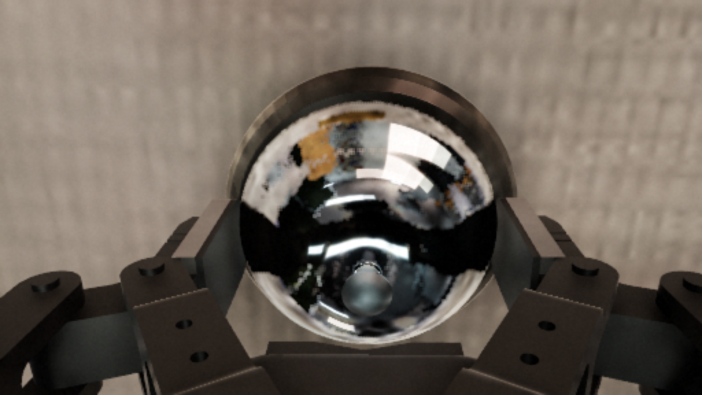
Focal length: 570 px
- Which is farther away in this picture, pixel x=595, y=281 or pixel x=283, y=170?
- pixel x=283, y=170
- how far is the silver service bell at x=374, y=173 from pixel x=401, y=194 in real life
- 0.7 centimetres
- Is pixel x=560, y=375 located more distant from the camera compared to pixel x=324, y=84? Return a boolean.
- false
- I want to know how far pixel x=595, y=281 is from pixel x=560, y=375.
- 3.7 centimetres
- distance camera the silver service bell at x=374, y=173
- 12.7 centimetres
